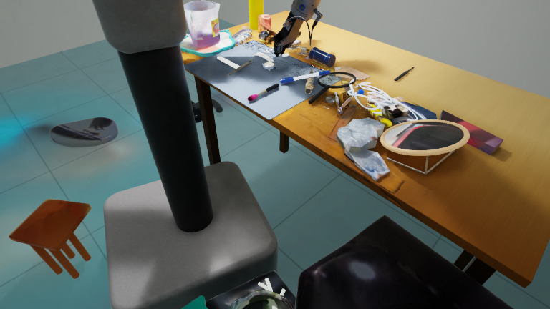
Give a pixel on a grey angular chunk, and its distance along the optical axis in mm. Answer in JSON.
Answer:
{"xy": [357, 131], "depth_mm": 667}

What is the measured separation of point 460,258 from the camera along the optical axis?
119.3 cm

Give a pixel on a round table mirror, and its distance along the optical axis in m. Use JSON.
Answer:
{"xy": [425, 144], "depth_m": 0.599}

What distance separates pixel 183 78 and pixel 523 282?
0.726 metres

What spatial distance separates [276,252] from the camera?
1032mm

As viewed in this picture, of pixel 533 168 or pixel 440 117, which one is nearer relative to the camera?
pixel 533 168

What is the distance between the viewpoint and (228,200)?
1.143m

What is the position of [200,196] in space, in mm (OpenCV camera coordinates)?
(-226, 128, 957)

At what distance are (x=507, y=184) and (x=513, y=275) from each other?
193 millimetres

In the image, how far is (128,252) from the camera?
0.984 meters

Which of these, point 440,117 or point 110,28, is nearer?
point 110,28

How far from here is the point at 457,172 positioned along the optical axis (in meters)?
0.609

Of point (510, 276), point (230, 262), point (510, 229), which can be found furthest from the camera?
point (230, 262)

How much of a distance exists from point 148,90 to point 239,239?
0.561 meters

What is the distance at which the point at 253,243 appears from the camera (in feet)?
3.322

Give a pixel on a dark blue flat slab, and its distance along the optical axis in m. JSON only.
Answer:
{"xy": [426, 115], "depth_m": 0.744}

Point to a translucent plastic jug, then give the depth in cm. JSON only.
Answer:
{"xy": [208, 19], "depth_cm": 95.2}

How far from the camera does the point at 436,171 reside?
610 millimetres

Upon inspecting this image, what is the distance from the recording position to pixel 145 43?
593mm

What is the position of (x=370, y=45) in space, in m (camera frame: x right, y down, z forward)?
(0.320, -0.366, 1.053)

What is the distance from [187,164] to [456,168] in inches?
25.07
